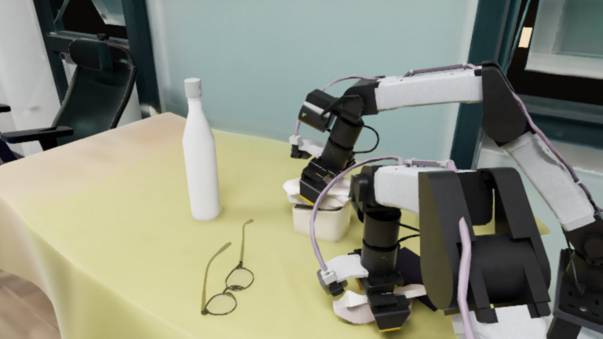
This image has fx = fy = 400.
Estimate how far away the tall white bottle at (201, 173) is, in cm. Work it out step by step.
Actual size: about 29.5 cm
Endpoints: (194, 98), (206, 221)
Size in pixels = sqrt((206 - 194)^2 + (221 - 98)^2) = 124 px
Distance = focal length * actual size / size in pixels = 400 * 29.5 / 124 = 95.2 cm
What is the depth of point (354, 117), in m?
0.762
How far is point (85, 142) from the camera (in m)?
1.411
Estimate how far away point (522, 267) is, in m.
0.345
